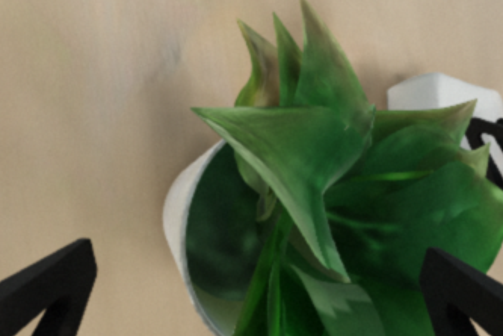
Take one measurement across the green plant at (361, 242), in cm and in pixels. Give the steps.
Actual size ~ 15.4 cm
Opposite edges: (167, 240), (501, 244)
Apparent size = sqrt((501 - 167)**2 + (244 - 240)**2) = 334 px
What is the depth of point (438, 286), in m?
0.094
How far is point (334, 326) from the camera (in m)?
0.114
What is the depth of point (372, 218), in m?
0.146
